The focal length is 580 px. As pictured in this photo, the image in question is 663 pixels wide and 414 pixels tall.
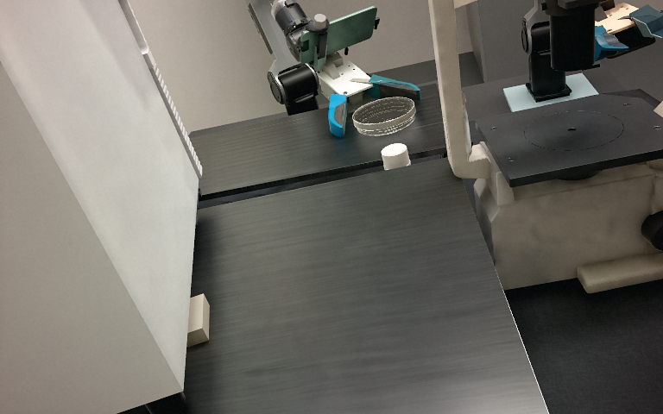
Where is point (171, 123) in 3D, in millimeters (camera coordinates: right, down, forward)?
(-202, -105, 726)

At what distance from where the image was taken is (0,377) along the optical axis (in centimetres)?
40.7

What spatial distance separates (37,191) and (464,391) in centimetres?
32.1

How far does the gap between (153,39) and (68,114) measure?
1.352 metres

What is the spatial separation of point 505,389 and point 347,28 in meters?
0.736

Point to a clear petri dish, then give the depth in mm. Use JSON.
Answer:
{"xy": [407, 123], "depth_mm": 893}

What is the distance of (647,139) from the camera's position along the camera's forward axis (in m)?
0.621

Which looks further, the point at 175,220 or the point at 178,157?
the point at 178,157

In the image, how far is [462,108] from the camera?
2.107 ft

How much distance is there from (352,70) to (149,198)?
591 mm

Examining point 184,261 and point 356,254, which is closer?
point 184,261

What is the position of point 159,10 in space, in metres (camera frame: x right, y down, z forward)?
(-0.511, -0.583, 1.711)

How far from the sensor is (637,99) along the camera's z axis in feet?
2.322

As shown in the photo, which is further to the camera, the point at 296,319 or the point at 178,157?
the point at 178,157

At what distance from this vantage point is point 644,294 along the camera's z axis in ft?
2.237

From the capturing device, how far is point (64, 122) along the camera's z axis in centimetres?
37.5

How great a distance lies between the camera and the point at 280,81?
1.253m

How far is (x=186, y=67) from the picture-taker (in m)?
1.843
